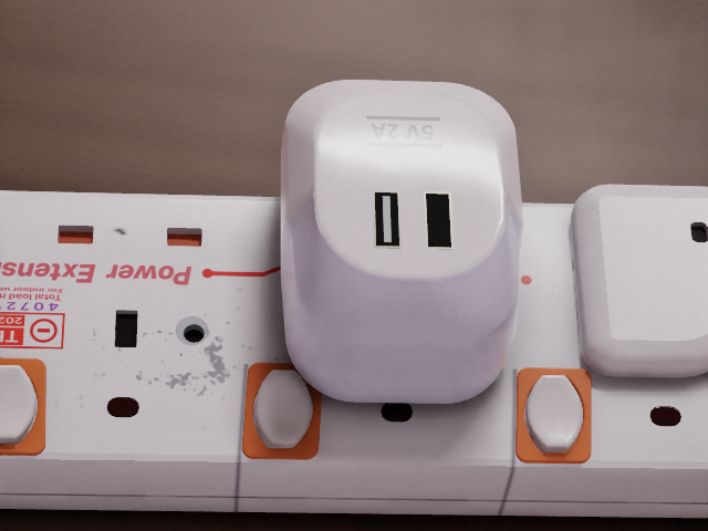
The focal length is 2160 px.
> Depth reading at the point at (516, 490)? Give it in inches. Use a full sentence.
The picture puts the point at (516, 490) at a depth of 17.0 inches.
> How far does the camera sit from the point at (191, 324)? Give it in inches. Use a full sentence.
The point at (191, 324) lies at roughly 17.0 inches from the camera.
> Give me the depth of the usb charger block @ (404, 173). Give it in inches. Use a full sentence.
The picture puts the usb charger block @ (404, 173) at a depth of 16.4 inches.
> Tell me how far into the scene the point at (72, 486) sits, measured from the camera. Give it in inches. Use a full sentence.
The camera is separated from the point at (72, 486) by 16.8 inches.
